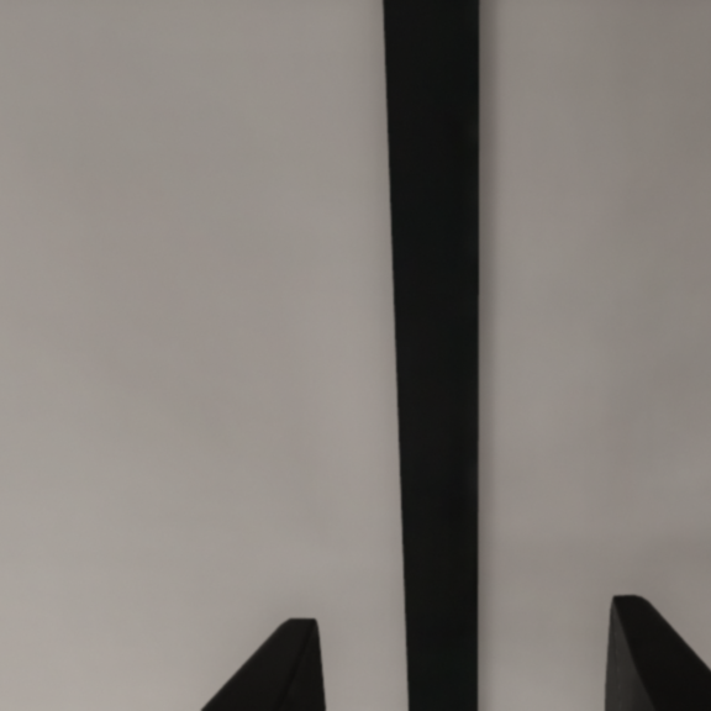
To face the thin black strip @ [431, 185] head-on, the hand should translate 0.3 centimetres to the left and 4.3 centimetres up.
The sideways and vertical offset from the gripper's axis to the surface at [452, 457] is 0.1 centimetres to the left and 1.4 centimetres up.
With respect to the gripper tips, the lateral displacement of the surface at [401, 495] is 0.7 centimetres to the left.
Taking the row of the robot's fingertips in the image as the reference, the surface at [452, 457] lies above it.
